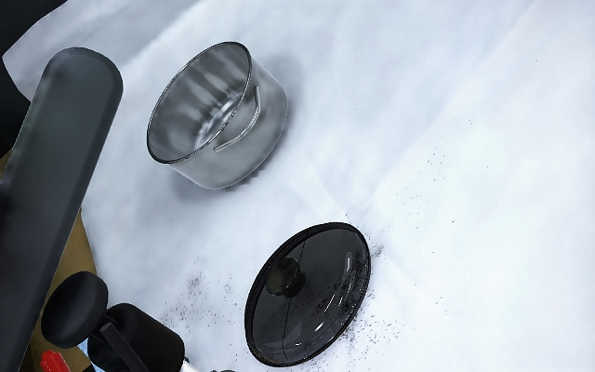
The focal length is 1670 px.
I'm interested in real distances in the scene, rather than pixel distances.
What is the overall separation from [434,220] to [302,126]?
0.221 meters

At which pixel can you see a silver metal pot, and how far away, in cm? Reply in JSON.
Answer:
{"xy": [214, 106], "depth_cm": 148.5}

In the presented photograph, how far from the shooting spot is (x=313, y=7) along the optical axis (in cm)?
148.6

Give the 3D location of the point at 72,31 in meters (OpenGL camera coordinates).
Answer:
(-0.219, 0.151, -1.635)

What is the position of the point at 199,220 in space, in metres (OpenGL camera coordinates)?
(-0.084, -0.030, -1.429)

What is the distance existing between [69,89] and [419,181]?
2.170ft

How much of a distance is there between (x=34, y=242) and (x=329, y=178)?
746 mm

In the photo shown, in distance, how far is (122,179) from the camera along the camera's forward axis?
61.29 inches

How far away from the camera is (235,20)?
1562 mm

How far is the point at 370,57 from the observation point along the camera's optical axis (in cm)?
138.4

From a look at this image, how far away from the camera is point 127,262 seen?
1469 millimetres

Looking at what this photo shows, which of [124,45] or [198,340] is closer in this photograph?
[198,340]

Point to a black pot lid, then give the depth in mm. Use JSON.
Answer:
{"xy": [299, 329], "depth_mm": 1222}

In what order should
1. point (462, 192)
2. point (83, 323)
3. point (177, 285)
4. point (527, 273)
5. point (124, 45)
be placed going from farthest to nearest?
1. point (124, 45)
2. point (177, 285)
3. point (462, 192)
4. point (527, 273)
5. point (83, 323)

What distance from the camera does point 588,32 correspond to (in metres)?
1.209

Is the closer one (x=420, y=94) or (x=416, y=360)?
(x=416, y=360)

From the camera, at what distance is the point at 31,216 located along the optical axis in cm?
59.6

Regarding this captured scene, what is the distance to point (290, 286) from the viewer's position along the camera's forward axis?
4.048ft

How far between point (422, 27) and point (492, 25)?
8.0 cm
